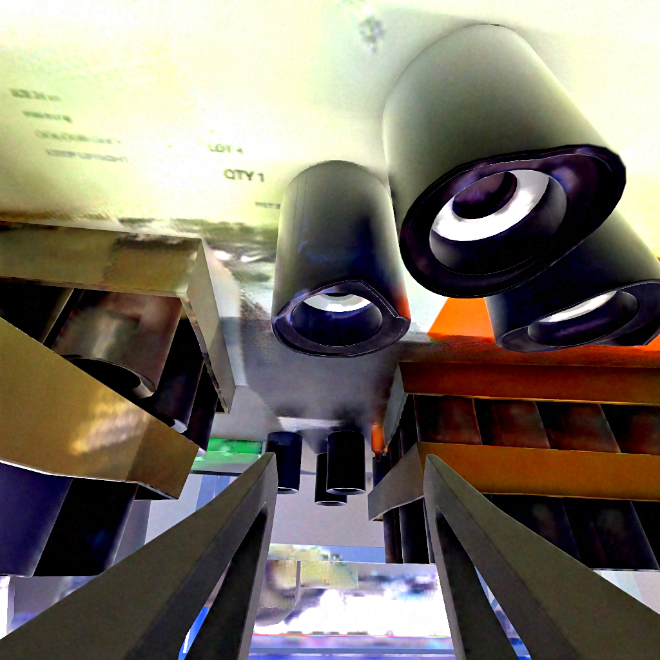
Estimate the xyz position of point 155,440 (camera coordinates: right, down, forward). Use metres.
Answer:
(-0.159, 0.101, 0.314)

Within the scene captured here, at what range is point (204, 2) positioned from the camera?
0.603 ft

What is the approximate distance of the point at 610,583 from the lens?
5.2 cm

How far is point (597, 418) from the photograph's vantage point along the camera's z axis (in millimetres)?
469

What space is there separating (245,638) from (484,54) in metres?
0.243

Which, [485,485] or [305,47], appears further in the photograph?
[485,485]

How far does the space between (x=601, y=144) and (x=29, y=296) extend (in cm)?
41.3

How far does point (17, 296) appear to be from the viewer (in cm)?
30.2

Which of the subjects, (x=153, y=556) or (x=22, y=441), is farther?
(x=22, y=441)

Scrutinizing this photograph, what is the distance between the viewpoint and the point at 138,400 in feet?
1.163

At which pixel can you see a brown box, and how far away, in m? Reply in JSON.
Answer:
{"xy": [45, 433], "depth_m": 0.210}

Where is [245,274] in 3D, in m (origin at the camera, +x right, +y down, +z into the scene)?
(-0.087, -0.057, 0.356)

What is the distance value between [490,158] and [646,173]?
0.725 ft

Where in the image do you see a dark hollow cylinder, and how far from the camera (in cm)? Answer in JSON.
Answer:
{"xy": [350, 242], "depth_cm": 20.7}

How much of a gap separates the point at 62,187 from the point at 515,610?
0.367 m

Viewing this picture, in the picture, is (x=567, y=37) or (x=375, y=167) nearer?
(x=567, y=37)

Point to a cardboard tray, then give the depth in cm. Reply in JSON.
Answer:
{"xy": [177, 266], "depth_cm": 29.2}

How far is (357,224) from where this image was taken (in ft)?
0.715

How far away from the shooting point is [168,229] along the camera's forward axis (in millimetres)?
310

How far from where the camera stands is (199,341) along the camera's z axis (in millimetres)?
356
